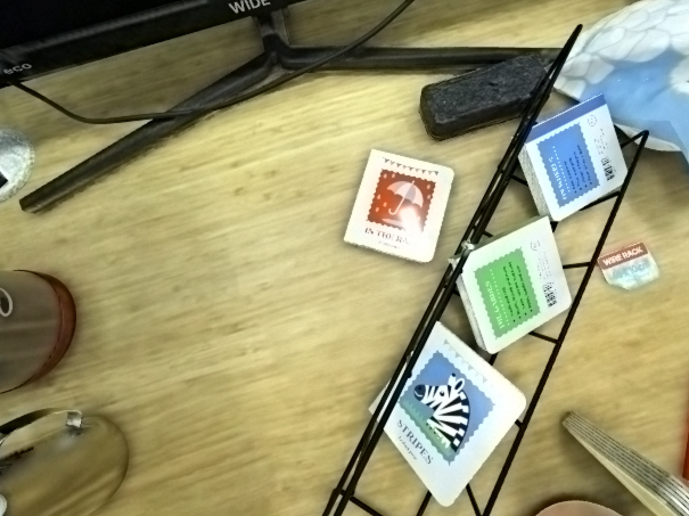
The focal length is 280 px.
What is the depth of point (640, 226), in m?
0.276
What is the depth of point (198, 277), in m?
0.285
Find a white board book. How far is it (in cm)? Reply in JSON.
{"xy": [510, 265], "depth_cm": 23.4}
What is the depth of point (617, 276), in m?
0.266
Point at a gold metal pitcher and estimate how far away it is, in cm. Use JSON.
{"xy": [79, 450], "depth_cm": 22.8}
